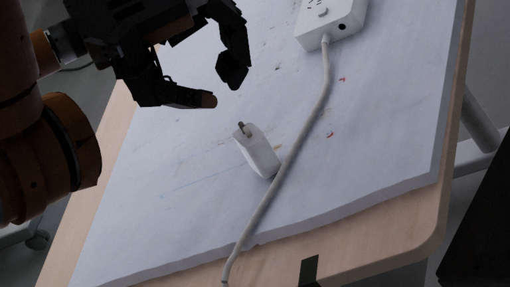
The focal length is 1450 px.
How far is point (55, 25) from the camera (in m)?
1.603
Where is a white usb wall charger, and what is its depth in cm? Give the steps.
Location: (255, 141)
Edges: (240, 121), (272, 175)
Apparent size = √((272 − 240)² + (175 − 121)²) = 63 px
True size ≈ 7.0 cm
Distance = focal length × true size / apparent size = 1450 × 7.0 / 63 = 161.1 cm
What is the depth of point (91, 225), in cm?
184.1
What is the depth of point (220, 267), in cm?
159.8
